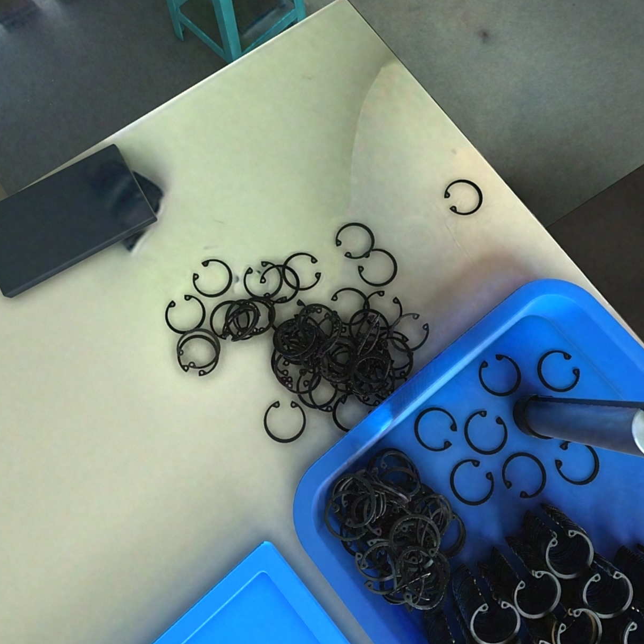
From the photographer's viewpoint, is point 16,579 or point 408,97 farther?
point 408,97

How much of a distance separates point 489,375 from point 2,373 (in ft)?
1.405

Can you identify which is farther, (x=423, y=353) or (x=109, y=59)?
(x=109, y=59)

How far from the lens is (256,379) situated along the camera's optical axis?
327 mm

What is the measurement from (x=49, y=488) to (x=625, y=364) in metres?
0.488

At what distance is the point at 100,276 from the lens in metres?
0.340

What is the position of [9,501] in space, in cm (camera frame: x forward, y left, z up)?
(30.7, 26.1, -15.0)

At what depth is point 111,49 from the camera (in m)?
1.219

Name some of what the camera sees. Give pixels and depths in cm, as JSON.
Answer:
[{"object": "dark grey block", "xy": [42, 218], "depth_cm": 33.8}]

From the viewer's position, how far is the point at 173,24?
1192 millimetres

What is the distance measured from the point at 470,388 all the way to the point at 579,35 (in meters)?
1.557

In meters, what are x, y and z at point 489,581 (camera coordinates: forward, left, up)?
(0.281, -0.125, -0.194)

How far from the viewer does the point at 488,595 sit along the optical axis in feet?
0.979

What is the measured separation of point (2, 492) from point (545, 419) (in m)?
0.442

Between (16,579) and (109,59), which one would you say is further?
(109,59)

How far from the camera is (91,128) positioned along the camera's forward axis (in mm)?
1170

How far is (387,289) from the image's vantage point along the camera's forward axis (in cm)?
34.2

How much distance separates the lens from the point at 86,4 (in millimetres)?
1247
